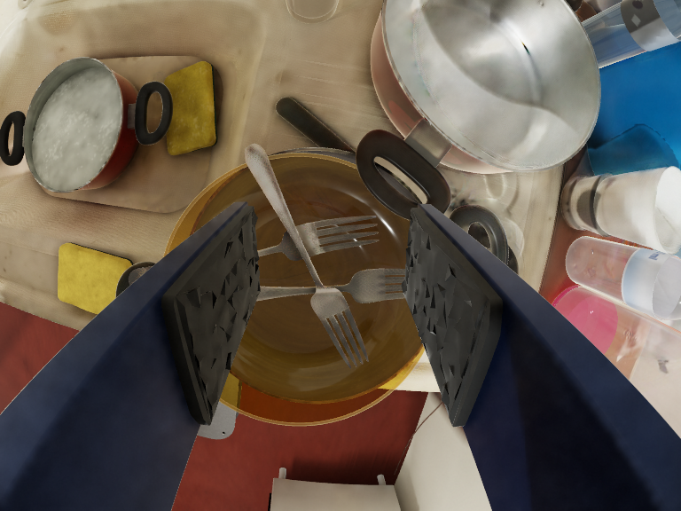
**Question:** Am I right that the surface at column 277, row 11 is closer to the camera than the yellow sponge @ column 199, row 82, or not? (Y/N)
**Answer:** Y

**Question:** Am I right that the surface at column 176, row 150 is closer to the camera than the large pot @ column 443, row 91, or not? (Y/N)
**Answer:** N

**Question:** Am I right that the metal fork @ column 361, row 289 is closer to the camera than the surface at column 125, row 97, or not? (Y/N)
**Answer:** Y

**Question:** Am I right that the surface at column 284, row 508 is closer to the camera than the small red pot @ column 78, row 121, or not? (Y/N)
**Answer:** N

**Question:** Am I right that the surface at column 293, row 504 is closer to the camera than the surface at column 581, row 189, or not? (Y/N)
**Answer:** N

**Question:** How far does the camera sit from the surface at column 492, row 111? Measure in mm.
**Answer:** 335

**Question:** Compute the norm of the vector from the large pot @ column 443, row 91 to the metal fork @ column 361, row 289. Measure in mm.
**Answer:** 235

